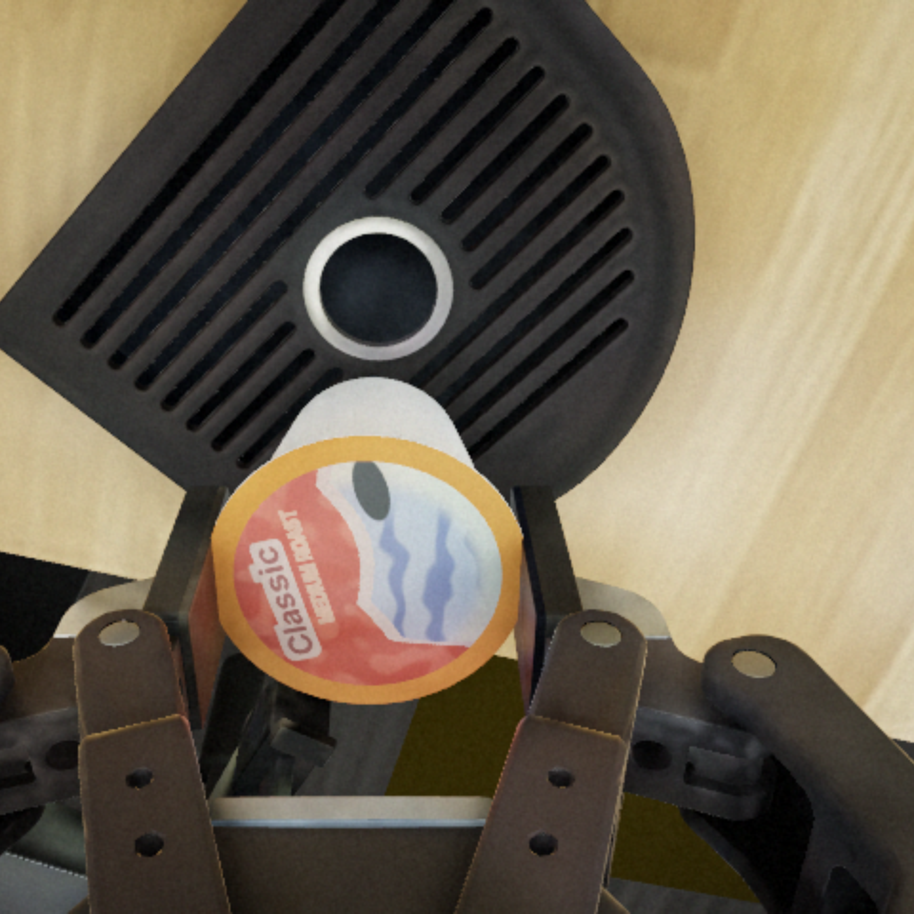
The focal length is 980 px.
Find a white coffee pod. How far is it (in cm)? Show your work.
Position in the image: (395, 515)
Endpoints: (281, 441), (447, 687)
Size in the image = sqrt((447 - 281)^2 + (687 - 441)^2) = 297 px
True size ≈ 5.0 cm
Distance from the camera = focal length * true size / size in the image = 980 * 5.0 / 297 = 16.5 cm
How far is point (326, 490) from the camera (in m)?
0.15
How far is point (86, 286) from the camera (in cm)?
21.2
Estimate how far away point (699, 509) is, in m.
0.24
